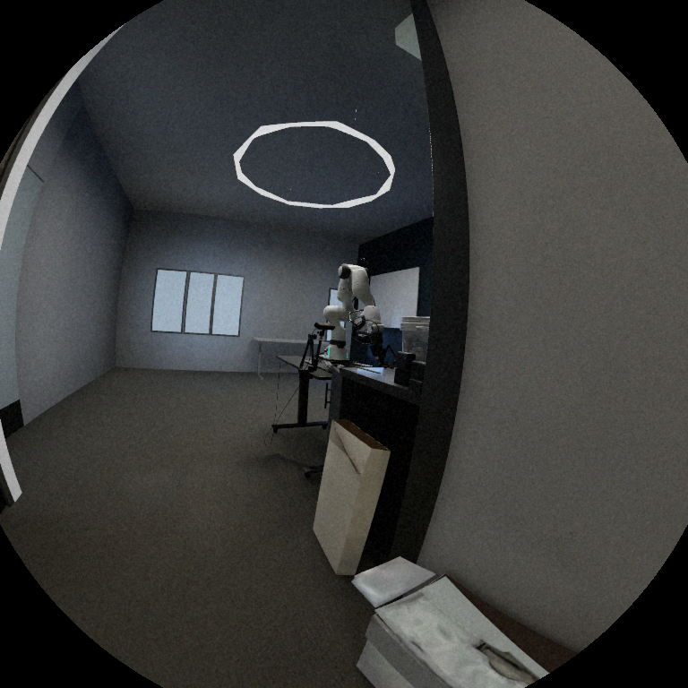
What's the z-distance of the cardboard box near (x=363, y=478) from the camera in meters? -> 0.865 m
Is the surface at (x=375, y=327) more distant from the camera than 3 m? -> no
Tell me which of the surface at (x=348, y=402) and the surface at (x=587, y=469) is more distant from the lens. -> the surface at (x=348, y=402)
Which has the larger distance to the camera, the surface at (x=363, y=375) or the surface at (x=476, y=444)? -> the surface at (x=363, y=375)
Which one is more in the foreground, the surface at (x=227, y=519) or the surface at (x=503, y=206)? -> the surface at (x=503, y=206)
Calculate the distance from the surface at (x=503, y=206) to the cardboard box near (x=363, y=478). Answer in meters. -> 0.928 m
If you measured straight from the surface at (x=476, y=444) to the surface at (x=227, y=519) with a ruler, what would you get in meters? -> 1.305 m
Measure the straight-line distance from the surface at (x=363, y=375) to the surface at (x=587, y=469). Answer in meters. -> 0.877 m
